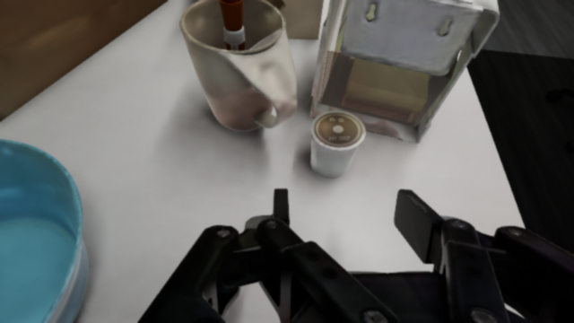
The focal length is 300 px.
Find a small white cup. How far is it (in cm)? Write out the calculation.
Pixel: (330, 152)
Edge pixels: (338, 110), (338, 177)
Size in the image = 177 - 110 = 67 px
Physical size: about 6.0 cm
Distance from the camera = focal length * physical size / size in the image = 300 * 6.0 / 67 = 26.9 cm
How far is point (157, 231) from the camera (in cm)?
24.5
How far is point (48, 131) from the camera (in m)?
0.30
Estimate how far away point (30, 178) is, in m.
0.22
